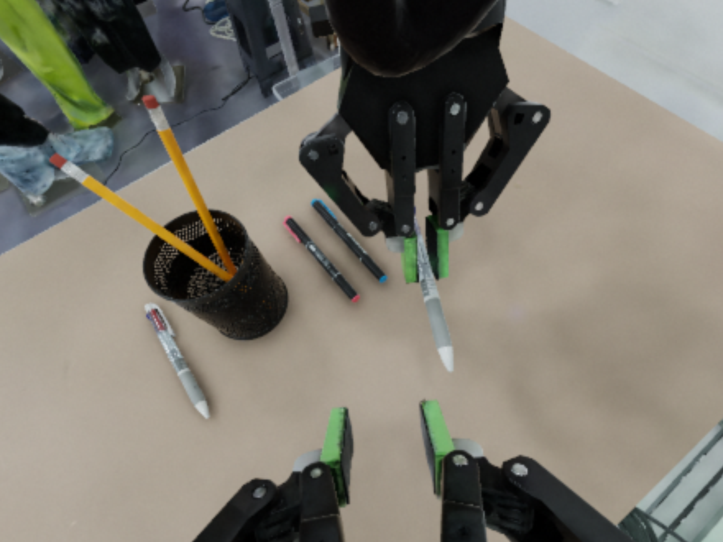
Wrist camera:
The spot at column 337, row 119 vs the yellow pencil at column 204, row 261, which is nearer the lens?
The spot at column 337, row 119.
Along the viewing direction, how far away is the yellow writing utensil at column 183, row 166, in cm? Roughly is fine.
23 centimeters.
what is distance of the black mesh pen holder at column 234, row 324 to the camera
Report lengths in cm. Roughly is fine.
28 centimeters.
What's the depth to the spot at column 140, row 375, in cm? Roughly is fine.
30 centimeters.
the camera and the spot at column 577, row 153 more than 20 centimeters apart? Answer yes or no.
Yes.
